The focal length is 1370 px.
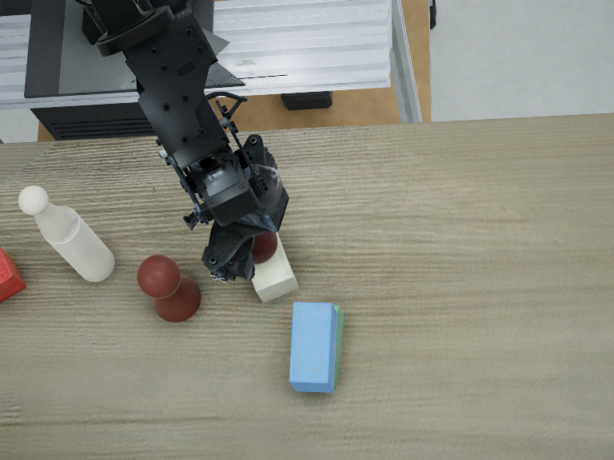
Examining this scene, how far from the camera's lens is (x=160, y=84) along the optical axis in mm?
813

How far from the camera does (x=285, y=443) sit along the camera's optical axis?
99.9cm

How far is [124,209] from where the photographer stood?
3.556 feet

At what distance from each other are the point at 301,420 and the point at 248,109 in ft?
2.53

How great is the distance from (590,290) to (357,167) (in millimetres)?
202

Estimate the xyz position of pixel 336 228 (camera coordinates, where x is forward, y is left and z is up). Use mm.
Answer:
(1051, -23, 2)

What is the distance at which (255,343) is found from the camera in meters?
1.03

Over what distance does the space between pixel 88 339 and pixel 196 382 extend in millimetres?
93

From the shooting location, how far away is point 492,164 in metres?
1.05

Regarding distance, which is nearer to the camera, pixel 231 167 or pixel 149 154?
pixel 231 167

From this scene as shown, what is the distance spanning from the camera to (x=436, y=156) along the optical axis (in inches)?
41.67

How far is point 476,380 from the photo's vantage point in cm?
99.4

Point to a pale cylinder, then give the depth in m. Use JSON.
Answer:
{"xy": [86, 247], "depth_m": 1.009}

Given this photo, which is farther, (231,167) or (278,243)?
(278,243)

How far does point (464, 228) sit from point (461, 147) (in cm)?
6.7

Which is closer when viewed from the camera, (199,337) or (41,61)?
(199,337)

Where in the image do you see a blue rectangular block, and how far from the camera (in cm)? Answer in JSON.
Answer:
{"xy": [311, 371], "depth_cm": 95.4}

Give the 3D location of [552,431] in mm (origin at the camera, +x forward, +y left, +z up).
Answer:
(973, -174, -143)

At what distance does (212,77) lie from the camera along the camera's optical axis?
1106 mm

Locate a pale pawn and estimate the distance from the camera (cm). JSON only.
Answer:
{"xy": [37, 200], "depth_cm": 93.3}
